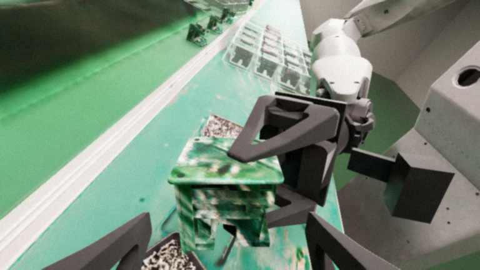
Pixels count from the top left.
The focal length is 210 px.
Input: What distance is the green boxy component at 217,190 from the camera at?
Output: The green boxy component at 217,190 sits about 0.120 metres away.
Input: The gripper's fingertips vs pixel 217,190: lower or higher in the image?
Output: The gripper's fingertips are lower in the image.
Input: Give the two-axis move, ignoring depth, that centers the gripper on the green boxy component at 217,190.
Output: Translate 0.007 metres left and 0.009 metres up.
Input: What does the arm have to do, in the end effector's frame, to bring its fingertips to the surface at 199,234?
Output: Measured from the fingertips in the gripper's frame, the surface at 199,234 lies 0.019 metres left, 0.021 metres down and 0.011 metres forward.
